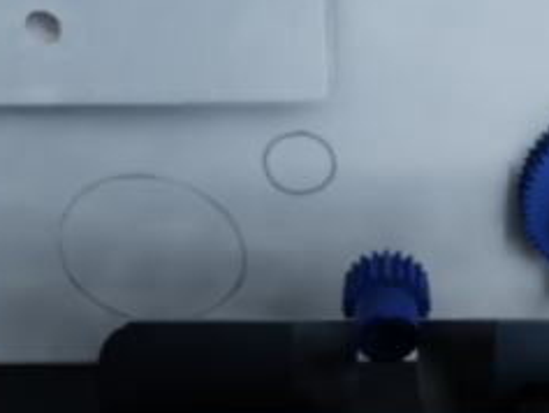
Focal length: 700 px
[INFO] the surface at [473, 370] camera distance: 11 centimeters.
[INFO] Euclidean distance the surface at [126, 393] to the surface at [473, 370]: 5 centimeters.
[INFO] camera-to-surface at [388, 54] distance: 20 centimeters.
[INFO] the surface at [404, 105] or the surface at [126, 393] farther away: The surface at [404, 105].
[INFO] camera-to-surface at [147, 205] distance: 24 centimeters.
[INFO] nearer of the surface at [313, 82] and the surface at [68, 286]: The surface at [313, 82].
